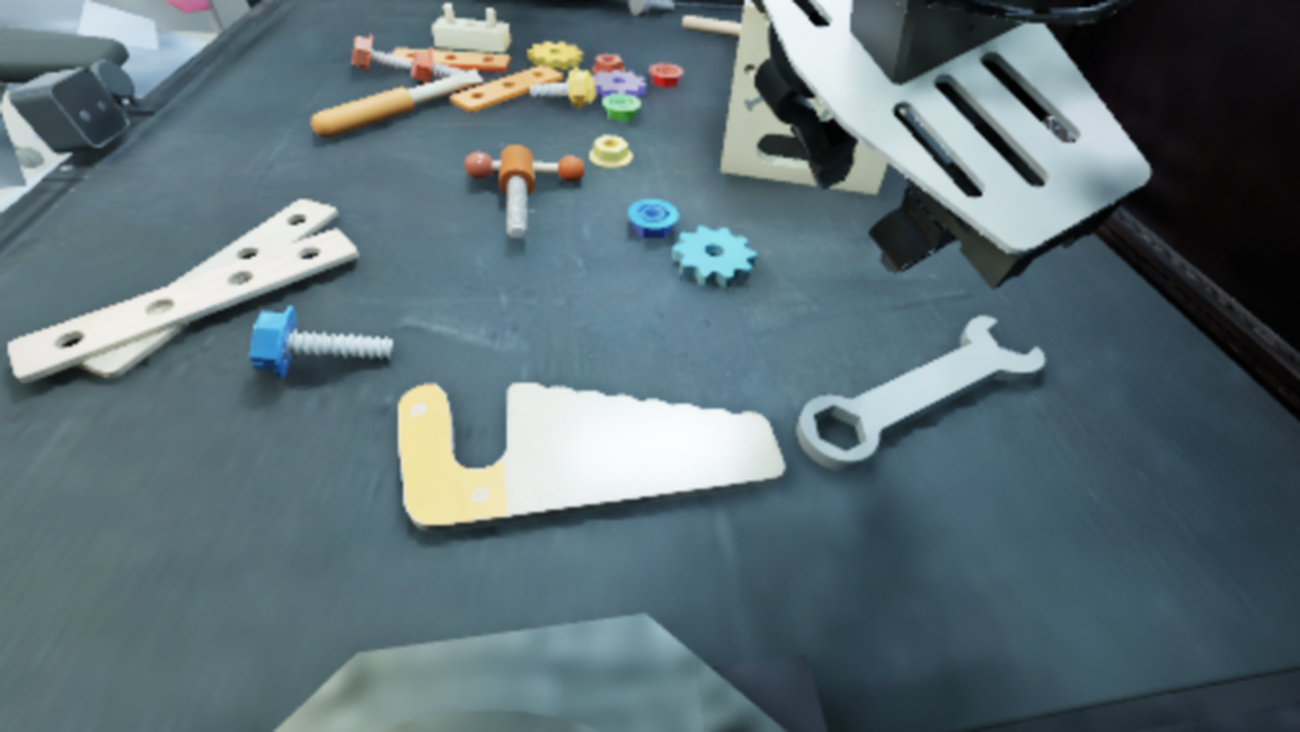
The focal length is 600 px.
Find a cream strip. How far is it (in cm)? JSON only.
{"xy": [32, 358], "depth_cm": 27.6}
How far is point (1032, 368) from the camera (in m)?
0.33
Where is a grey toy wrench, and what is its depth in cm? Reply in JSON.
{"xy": [962, 363], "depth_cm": 33.1}
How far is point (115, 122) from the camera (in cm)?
42.8
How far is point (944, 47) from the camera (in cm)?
17.0
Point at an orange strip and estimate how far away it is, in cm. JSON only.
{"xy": [531, 76], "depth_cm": 57.4}
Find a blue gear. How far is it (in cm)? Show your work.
Pixel: (688, 252)
Edge pixels: (671, 257), (757, 257)
Span in pixels = 757 - 671 = 86 px
True span ~ 5.5 cm
Depth = focal length * true span / span in pixels = 600 * 5.5 / 86 = 38.4 cm
